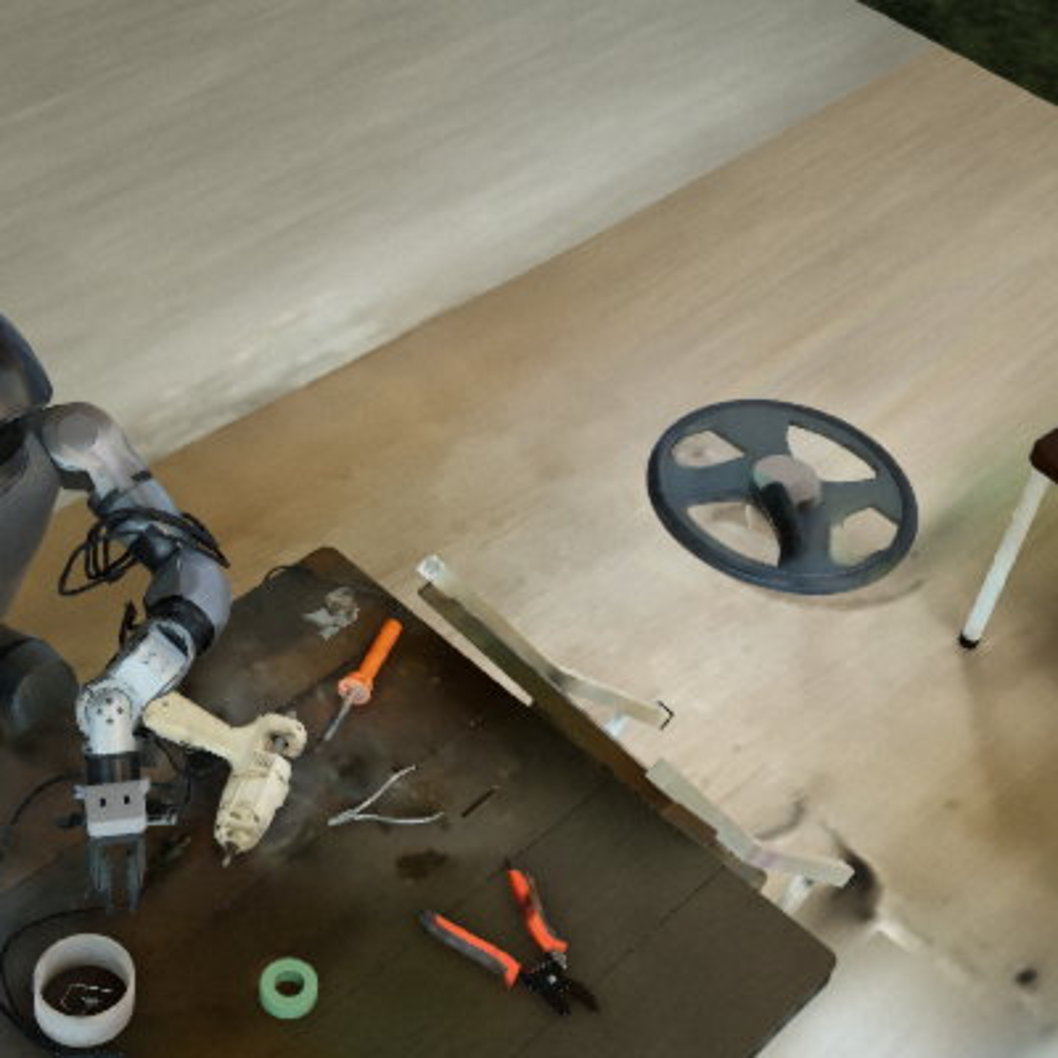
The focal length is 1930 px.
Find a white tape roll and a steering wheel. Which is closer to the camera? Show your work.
White tape roll: at (80, 1030), depth: about 167.5 cm
Steering wheel: at (789, 506), depth: about 329.9 cm
Depths: 167.5 < 329.9
Closer to the camera: white tape roll
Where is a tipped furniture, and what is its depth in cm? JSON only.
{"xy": [651, 789], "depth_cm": 183.9}
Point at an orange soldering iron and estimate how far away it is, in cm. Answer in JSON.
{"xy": [353, 686], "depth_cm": 199.3}
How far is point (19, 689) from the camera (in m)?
2.103
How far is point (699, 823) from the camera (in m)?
1.906
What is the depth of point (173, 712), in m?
1.936
